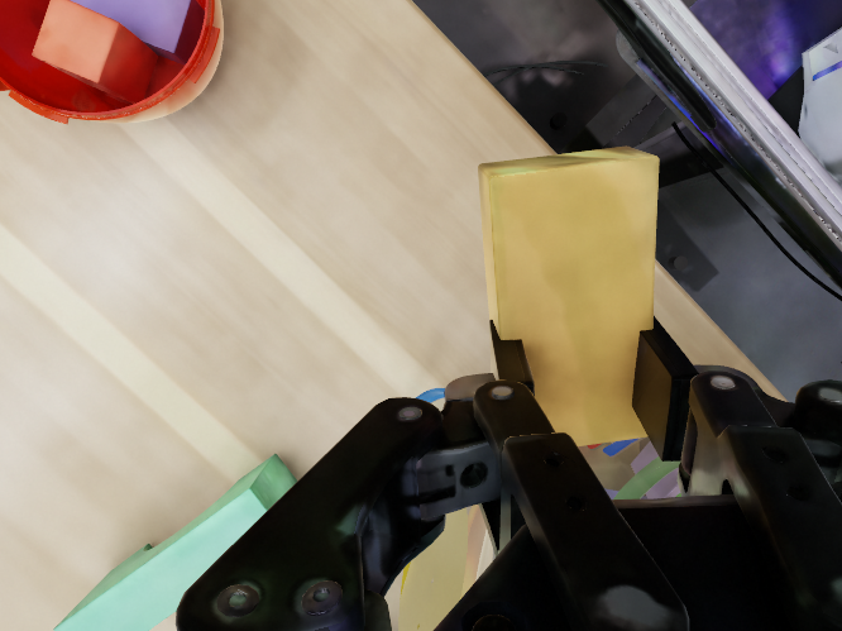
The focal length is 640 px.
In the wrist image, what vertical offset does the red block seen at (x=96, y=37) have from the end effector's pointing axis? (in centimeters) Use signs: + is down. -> -8.0
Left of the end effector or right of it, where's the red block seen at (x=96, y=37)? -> left
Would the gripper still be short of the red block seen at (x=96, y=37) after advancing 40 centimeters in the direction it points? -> No
